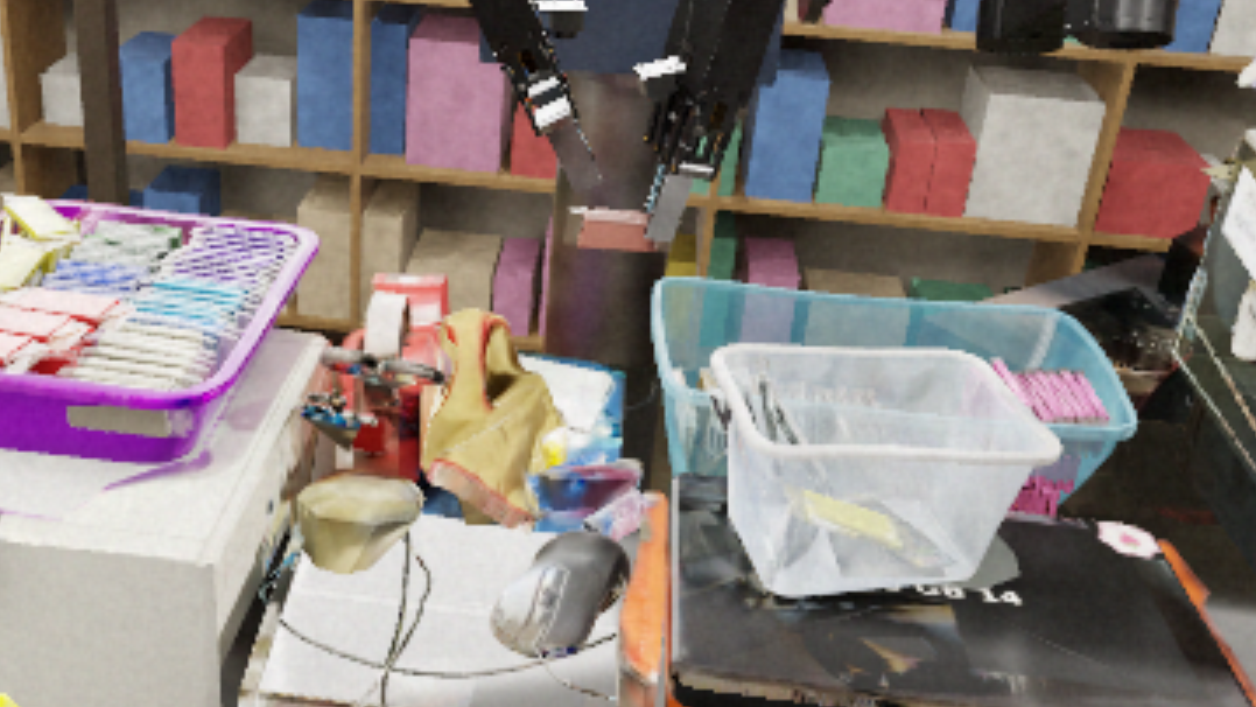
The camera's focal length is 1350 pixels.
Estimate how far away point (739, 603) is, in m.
0.862
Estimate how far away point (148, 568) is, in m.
0.804
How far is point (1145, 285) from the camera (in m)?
2.510
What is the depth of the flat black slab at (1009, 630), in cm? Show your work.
True size: about 34.9 cm
Opposite edges: (668, 585), (1227, 660)
Apparent size = sqrt((1227 - 668)^2 + (660 - 585)^2) = 564 px
Depth = focal length * true size / apparent size = 1350 * 34.9 / 564 = 83.5 cm
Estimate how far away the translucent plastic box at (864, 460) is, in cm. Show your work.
True size: about 20.6 cm
Opposite edges: (731, 474), (1059, 441)
Apparent size = sqrt((1059 - 731)^2 + (474 - 441)^2) = 330 px
Depth = focal length * true size / apparent size = 1350 * 20.6 / 330 = 84.3 cm
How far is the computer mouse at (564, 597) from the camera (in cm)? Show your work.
True size: about 6.0 cm
Opposite edges: (528, 567), (594, 622)
Apparent size = sqrt((594 - 528)^2 + (622 - 567)^2) = 86 px
Depth = focal length * true size / apparent size = 1350 * 6.0 / 86 = 94.2 cm
